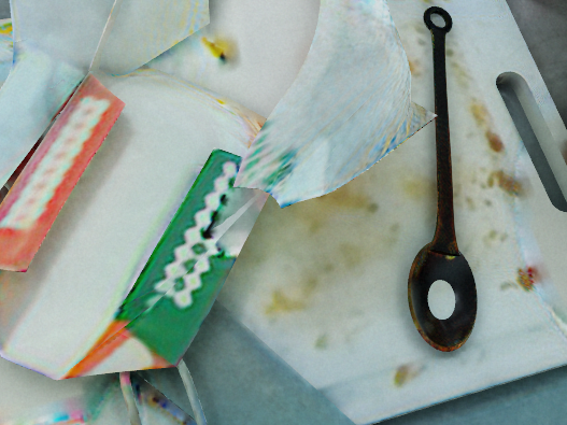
Is the spot at (421, 349) at a shallower depth than the spot at (155, 356)? Write 1 for yes and 0 for no.
=> 0
Give the 3D distance separating the spot at (398, 379) and the black long handled spoon seen at (426, 261). I need it in m.
=> Roughly 0.061m
Tell me how far into the scene the black long handled spoon seen at (426, 261) sits, measured from the camera. I need it in m.
=> Roughly 0.416m
How far does the spot at (398, 379) lie from the point of view of this shot (m)?
=> Roughly 0.397m
